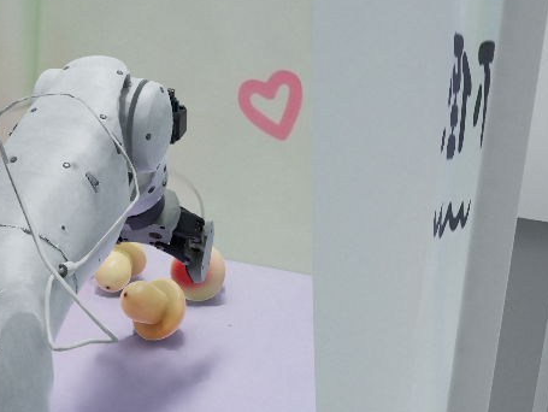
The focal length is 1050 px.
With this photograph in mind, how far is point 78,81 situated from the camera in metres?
0.784

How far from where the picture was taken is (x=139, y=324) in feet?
3.623

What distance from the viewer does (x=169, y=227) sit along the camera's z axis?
3.118 feet

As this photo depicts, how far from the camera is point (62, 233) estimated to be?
0.676 m

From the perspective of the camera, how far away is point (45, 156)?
2.330ft

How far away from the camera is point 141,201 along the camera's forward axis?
2.924 feet

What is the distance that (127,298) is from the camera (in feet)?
3.488

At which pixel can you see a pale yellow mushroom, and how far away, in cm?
(161, 301), 108.0 cm
